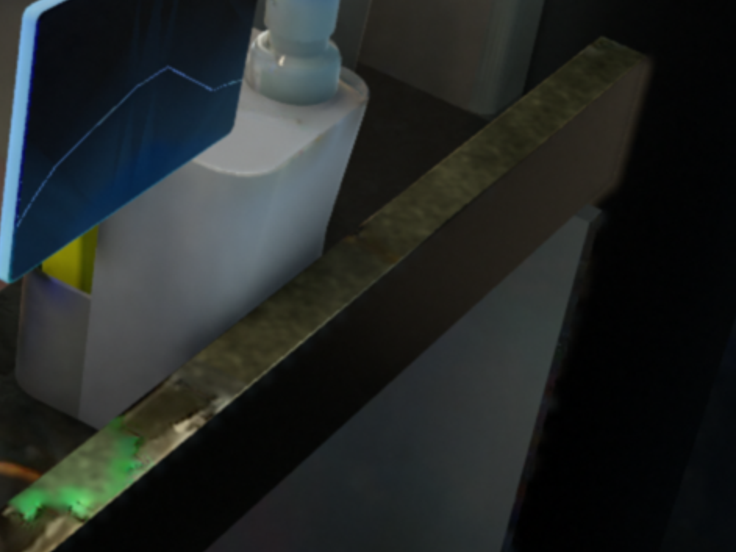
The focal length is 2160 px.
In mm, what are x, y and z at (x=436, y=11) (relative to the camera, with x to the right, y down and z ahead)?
(37, -140, 1147)

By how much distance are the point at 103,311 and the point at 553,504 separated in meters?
0.859

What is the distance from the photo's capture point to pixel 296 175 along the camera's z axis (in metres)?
0.833

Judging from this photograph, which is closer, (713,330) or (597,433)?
(597,433)

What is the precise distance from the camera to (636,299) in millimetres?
1622

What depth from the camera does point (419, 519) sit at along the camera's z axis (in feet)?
4.225

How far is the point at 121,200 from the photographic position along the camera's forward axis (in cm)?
66.9

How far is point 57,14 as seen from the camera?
589 millimetres

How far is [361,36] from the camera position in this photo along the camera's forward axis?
1129 millimetres

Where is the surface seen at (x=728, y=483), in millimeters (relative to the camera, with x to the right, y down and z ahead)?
(375, 216, 2243)

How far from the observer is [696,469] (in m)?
2.258

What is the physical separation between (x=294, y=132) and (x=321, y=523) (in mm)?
541

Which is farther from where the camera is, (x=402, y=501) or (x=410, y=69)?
(x=402, y=501)

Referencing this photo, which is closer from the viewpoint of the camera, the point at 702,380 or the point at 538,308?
the point at 538,308

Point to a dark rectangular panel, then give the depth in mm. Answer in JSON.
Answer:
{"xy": [175, 60], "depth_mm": 660}

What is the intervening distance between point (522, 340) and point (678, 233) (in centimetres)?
49.0

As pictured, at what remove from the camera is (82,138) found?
0.631 meters

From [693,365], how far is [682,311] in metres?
0.139
